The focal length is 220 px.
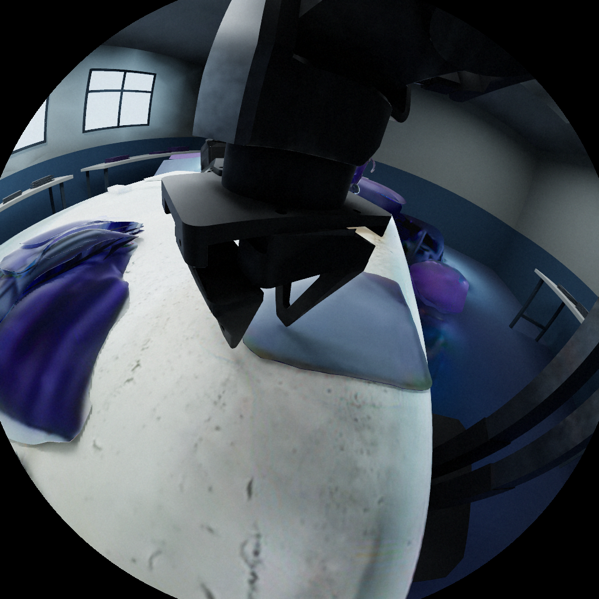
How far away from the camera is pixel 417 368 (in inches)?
6.40

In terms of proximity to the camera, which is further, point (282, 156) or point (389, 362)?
point (389, 362)

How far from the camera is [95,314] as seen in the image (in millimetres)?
132

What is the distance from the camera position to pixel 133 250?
225 millimetres

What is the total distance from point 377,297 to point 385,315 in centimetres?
3.0

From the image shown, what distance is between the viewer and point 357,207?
0.096 meters

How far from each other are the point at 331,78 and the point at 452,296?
1.652m

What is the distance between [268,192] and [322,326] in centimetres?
13.2

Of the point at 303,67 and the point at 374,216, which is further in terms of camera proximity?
the point at 374,216

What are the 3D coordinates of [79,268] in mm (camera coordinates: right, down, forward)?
(-214, -30, 140)

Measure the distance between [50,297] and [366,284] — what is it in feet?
1.037

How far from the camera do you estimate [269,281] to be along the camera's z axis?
78mm

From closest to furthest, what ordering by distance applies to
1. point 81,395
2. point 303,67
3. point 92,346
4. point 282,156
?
point 303,67 < point 282,156 < point 81,395 < point 92,346

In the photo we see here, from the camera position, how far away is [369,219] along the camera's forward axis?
0.305 ft

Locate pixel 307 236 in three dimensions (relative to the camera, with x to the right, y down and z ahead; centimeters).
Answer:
(0.3, -2.2, 7.6)

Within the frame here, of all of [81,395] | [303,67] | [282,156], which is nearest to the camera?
[303,67]

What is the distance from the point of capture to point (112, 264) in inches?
7.16

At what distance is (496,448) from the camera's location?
236mm

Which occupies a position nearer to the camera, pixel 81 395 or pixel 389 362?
pixel 81 395

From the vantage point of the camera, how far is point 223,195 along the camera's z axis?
70 millimetres

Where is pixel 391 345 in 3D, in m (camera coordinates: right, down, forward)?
(0.080, 0.040, 0.180)

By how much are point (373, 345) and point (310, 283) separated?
3.62 inches

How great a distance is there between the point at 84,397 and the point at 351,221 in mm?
187
